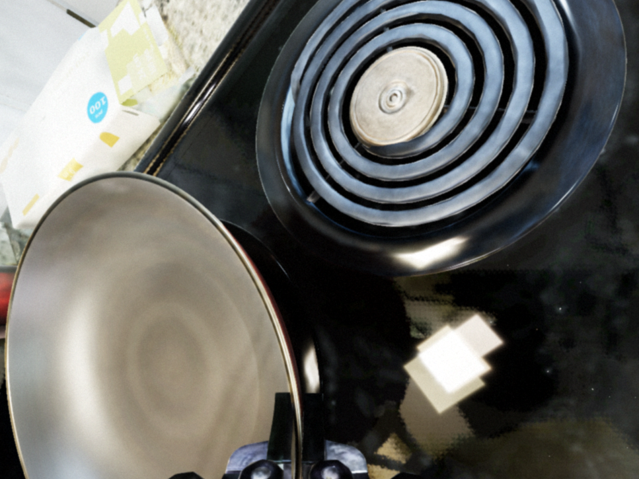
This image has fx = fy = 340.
Prompt: What is the remaining forward travel for the fingers to reach the stove burner coil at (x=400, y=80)?
Response: approx. 67 mm

Prompt: How close are the fingertips to the white packet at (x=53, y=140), distance-wise?
Response: approx. 420 mm

Prompt: Which horizontal and vertical shift centers the end effector on the stove burner coil?
Response: right by 53 mm and up by 148 mm

